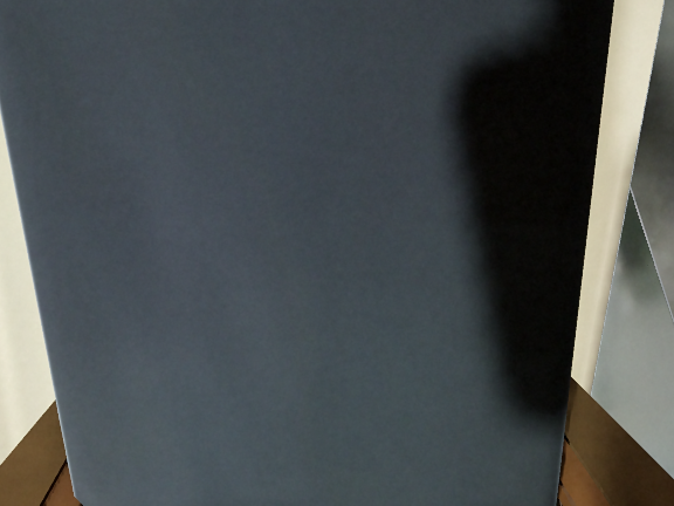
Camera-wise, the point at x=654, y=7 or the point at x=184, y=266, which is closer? the point at x=184, y=266
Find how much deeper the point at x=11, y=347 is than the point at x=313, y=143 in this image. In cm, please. 10.0 centimetres
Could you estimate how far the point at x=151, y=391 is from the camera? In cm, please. 4.4 centimetres
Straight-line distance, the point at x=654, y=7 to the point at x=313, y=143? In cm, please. 11.4 centimetres
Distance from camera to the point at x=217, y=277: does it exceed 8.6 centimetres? no
